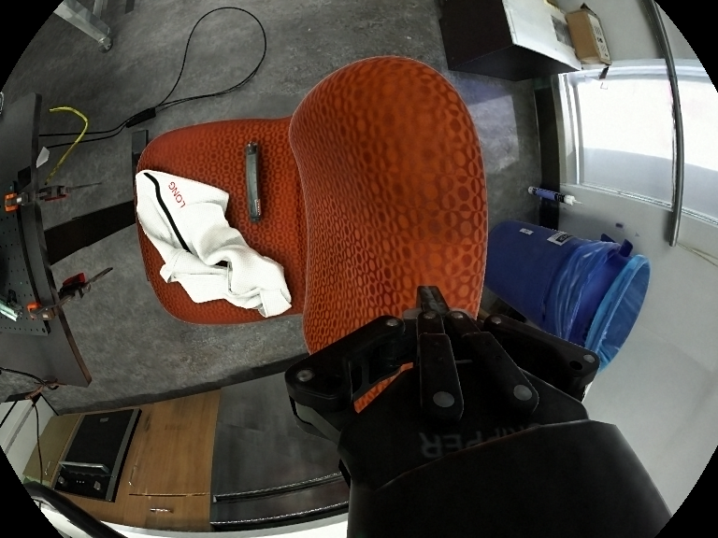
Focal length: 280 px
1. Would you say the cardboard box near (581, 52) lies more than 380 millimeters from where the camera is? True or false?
True.
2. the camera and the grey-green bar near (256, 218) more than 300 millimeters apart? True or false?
True.
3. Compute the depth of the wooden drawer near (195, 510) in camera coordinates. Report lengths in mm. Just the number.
572
